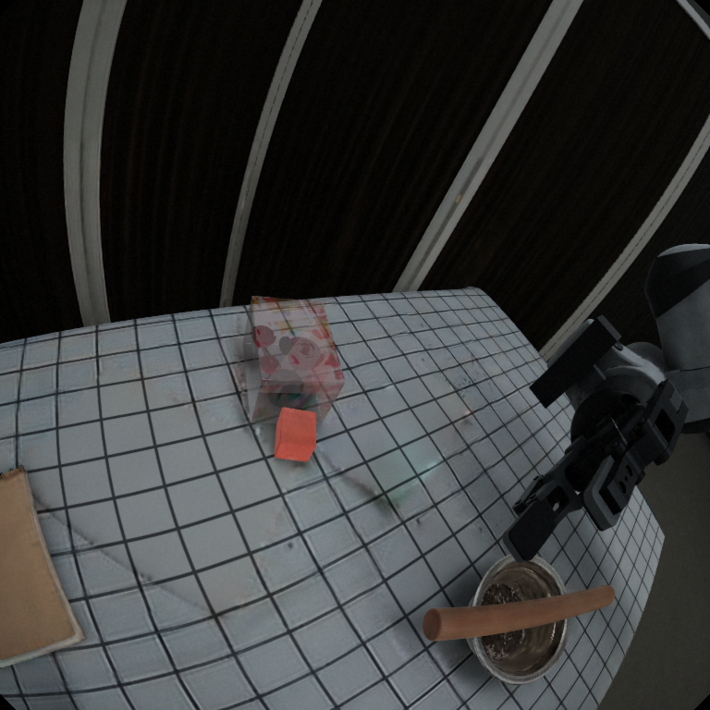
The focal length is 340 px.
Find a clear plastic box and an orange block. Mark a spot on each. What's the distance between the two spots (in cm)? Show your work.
Clear plastic box: pixel (303, 355), depth ≈ 30.1 cm
Orange block: pixel (302, 429), depth ≈ 29.4 cm
Offset in the image plane ≈ 6.6 cm
Depth offset = 30.1 - 29.4 = 0.7 cm
Total distance = sqrt(offset in the image plane^2 + depth offset^2) = sqrt(6.6^2 + 0.7^2) = 6.6 cm
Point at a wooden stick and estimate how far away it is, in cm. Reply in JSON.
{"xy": [475, 622], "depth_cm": 17.9}
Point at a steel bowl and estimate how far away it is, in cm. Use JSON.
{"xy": [536, 654], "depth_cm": 20.0}
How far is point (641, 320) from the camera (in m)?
0.773
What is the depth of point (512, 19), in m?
0.395
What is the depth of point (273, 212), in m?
0.829
